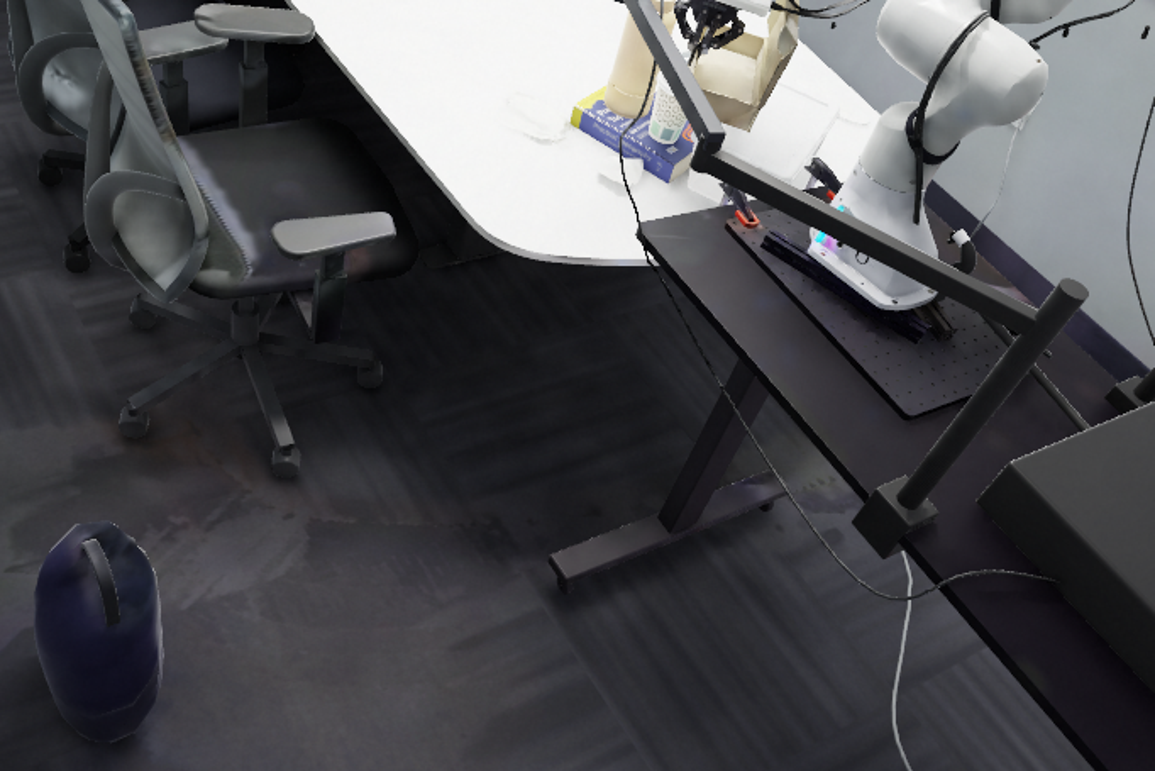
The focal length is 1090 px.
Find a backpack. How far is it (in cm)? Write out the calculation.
Position in the image: (99, 692)
Endpoints: (34, 636), (162, 627)
Span in the image = sqrt((162 - 34)**2 + (636 - 627)**2) = 128 px
True span ~ 20.0 cm
Distance = focal length * true span / span in the image = 1090 * 20.0 / 128 = 170.3 cm
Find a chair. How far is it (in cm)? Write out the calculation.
Position in the image: (293, 197)
Endpoints: (89, 239), (416, 237)
Span in the image = sqrt((416 - 89)**2 + (239 - 237)**2) = 327 px
True span ~ 61.9 cm
Distance = focal length * true span / span in the image = 1090 * 61.9 / 327 = 206.3 cm
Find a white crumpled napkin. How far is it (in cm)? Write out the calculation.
Position in the image: (534, 117)
Endpoints: (508, 106), (570, 130)
Span in the image = sqrt((570 - 508)**2 + (130 - 106)**2) = 66 px
True span ~ 13.2 cm
Distance = focal length * true span / span in the image = 1090 * 13.2 / 66 = 218.0 cm
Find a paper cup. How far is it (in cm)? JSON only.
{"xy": [673, 124], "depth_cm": 206.7}
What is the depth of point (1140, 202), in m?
2.99
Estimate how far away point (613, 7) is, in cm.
249.1
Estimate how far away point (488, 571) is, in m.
2.37
